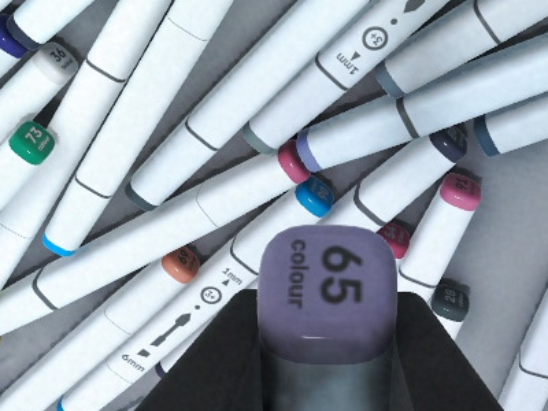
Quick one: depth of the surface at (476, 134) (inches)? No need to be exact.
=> Roughly 13 in.
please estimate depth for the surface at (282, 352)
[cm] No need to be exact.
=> About 10 cm.
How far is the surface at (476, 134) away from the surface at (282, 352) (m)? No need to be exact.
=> I'd say 0.24 m.
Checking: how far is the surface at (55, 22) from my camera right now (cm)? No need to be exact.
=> Maybe 34 cm.
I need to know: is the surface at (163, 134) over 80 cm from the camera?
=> no
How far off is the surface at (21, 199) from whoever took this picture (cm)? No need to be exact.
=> I'd estimate 38 cm.
